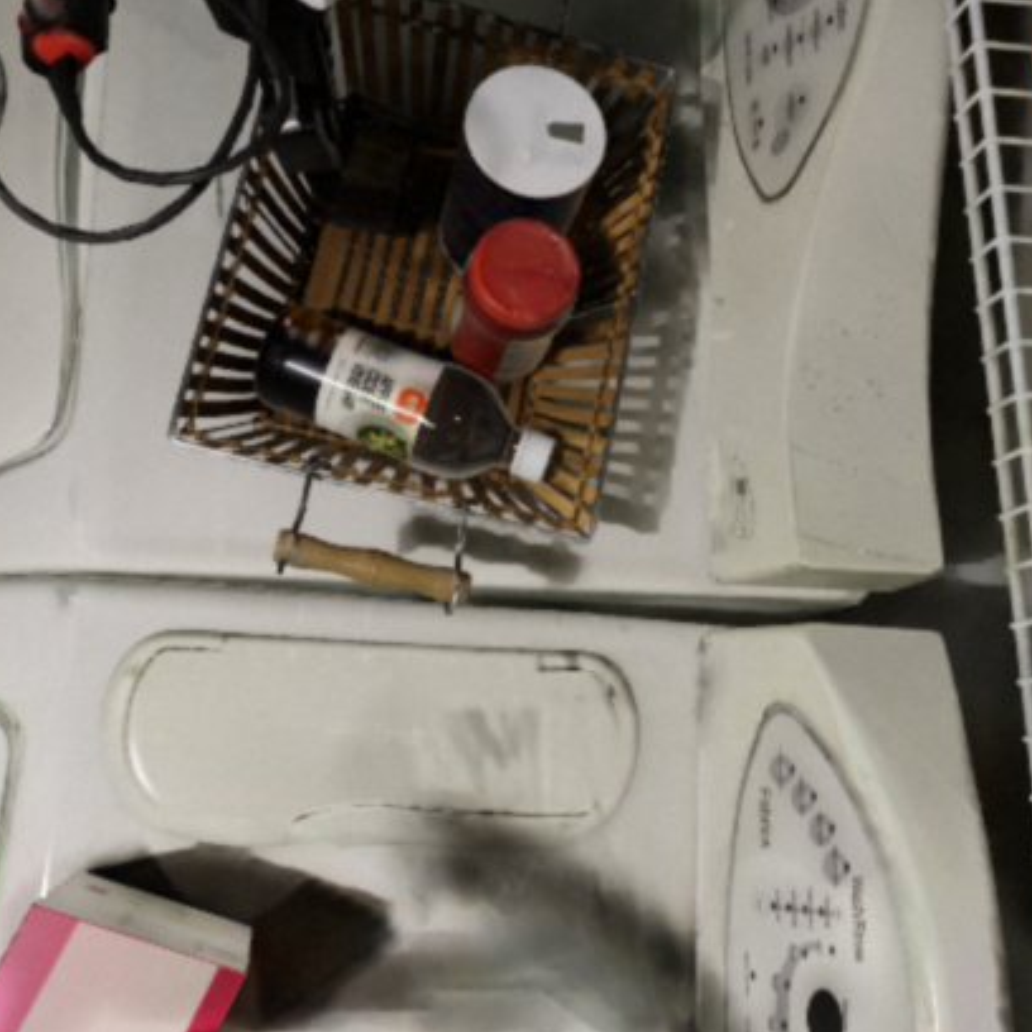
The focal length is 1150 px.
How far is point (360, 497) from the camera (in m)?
0.765
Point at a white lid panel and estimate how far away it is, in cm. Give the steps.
Location: (259, 752)
Opposite edges: (101, 731), (637, 761)
Size in the image = sqrt((637 - 101)^2 + (761 - 731)^2) = 537 px
Physical size: about 33.5 cm
Depth = focal length * physical size / size in the image = 1150 * 33.5 / 537 = 71.7 cm
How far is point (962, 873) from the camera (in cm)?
64.0
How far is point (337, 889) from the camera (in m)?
0.709
